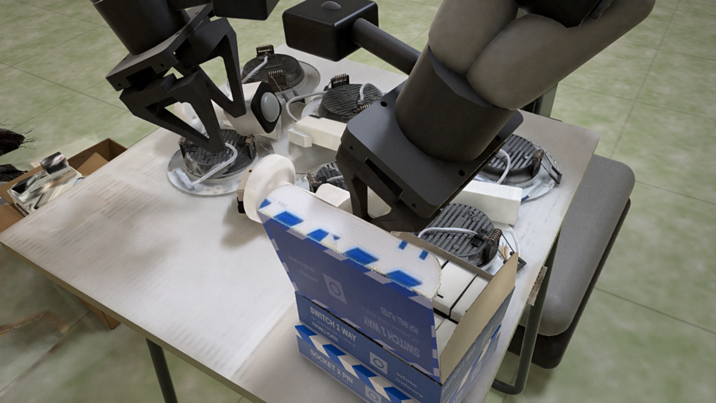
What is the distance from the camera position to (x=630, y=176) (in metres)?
1.10

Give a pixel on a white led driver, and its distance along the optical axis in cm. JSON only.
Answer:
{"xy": [305, 130], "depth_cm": 56.8}

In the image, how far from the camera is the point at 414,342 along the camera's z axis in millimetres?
297

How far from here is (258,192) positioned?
48.7cm

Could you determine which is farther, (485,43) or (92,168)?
(92,168)

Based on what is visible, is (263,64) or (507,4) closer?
(507,4)

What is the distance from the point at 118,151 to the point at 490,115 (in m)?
1.28

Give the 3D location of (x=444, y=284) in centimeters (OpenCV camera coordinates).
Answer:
(6.0, 5.7, 37.5)

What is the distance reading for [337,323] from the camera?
35.9 cm

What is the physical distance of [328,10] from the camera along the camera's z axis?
30.4 cm

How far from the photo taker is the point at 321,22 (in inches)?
11.59

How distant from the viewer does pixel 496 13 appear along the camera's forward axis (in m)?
0.24

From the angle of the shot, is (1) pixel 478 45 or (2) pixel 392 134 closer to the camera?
(1) pixel 478 45

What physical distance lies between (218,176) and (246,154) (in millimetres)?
39

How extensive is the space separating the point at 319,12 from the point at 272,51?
1.341ft

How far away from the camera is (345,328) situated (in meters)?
0.35

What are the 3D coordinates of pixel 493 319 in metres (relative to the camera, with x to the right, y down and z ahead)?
(0.090, 0.078, 0.358)

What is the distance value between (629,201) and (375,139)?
1.06 m
